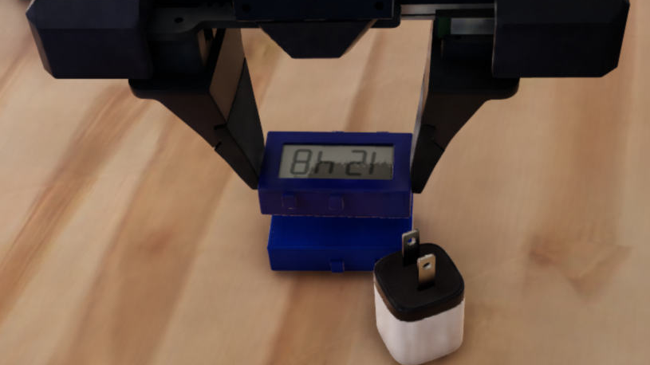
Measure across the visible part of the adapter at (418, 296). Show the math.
Real span ≈ 3.4 cm
Edges: (374, 299), (464, 294)
Apparent span = sqrt((464 - 374)^2 + (299 - 294)^2) = 90 px
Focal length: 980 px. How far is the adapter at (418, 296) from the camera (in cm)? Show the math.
Distance from the camera = focal length * real span / apparent span = 980 * 3.4 / 90 = 37.0 cm
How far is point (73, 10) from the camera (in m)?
0.308
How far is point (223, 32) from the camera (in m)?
0.341
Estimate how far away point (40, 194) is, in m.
0.453
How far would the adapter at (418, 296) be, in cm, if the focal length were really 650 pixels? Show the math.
Distance from the camera = focal length * real span / apparent span = 650 * 3.4 / 90 = 24.6 cm
